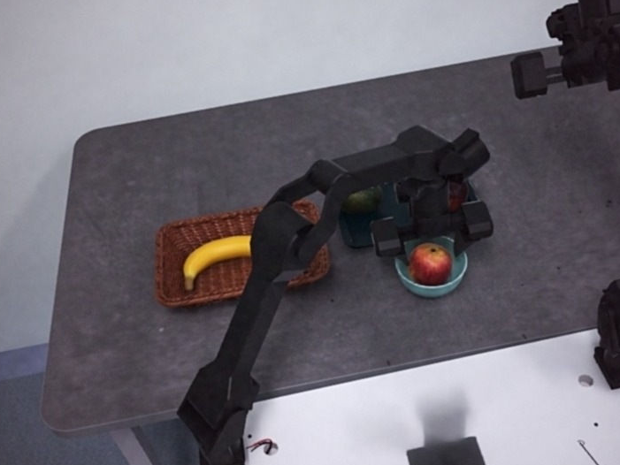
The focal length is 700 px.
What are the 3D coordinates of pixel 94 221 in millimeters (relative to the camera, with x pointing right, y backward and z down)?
(-436, -1426, -22)

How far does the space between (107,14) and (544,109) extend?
953 millimetres

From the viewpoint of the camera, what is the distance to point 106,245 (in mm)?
1374

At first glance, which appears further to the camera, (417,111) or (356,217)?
(417,111)

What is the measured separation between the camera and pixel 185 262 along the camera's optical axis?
49.85 inches

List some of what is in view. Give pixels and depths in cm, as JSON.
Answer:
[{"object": "yellow banana", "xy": [213, 249], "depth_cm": 126.5}]

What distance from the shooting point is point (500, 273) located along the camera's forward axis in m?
1.217

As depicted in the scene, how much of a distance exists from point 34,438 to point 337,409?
1244 millimetres

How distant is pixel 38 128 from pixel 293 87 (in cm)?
60.4

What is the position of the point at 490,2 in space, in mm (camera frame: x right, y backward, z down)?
(411, -1601, -525)

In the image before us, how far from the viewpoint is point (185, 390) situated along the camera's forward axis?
112.3 centimetres

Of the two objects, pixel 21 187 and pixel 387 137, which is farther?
pixel 21 187

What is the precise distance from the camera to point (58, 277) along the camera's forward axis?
132.8 cm

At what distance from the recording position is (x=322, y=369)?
112.2 centimetres

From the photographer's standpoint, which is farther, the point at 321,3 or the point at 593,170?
the point at 321,3

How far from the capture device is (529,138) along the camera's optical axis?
4.782 feet

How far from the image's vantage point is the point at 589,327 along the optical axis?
1.121 meters

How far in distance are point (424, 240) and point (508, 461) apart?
400mm
